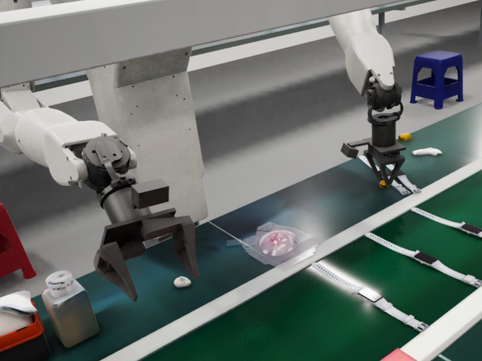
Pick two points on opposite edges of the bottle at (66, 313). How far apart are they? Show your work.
Real size: about 7.3 cm
Opposite edges: (50, 320), (91, 305)
Apparent size = sqrt((91 - 50)^2 + (320 - 305)^2) = 44 px
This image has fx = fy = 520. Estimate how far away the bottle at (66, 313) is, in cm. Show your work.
Depth = focal length * real size / apparent size = 520 * 7.3 / 44 = 86.3 cm
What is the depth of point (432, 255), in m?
1.03
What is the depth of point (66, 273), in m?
0.87
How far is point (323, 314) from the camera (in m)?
0.90
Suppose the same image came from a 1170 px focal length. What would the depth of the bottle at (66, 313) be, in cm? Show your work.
Depth = focal length * real size / apparent size = 1170 * 7.3 / 44 = 194.1 cm
